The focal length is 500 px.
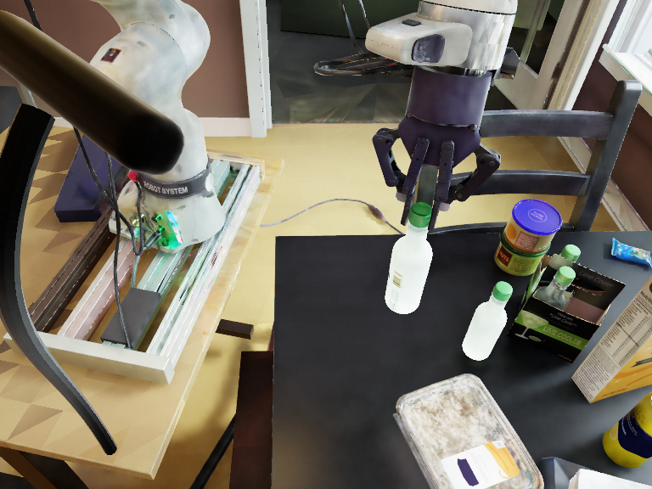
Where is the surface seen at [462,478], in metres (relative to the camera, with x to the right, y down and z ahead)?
(0.172, 0.296, 0.629)

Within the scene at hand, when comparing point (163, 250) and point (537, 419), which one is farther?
point (163, 250)

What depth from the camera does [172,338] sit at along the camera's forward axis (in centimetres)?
81.6

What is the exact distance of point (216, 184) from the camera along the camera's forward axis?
1093 millimetres

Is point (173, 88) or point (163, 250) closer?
point (173, 88)

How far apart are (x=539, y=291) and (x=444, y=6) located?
0.53m

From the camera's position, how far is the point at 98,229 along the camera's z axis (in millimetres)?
984

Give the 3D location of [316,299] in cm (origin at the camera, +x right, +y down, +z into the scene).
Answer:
(-1.8, 10.1, 91.3)

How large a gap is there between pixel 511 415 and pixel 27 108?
75.4 cm

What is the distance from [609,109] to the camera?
96.8 cm

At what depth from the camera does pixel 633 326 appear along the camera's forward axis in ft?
2.21

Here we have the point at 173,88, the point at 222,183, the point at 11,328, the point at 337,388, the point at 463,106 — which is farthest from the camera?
the point at 222,183

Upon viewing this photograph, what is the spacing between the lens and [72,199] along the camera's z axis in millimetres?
1052

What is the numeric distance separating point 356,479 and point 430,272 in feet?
1.38

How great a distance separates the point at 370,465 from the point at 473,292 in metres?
0.39

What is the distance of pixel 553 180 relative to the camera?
3.455 ft

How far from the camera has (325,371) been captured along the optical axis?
2.657ft
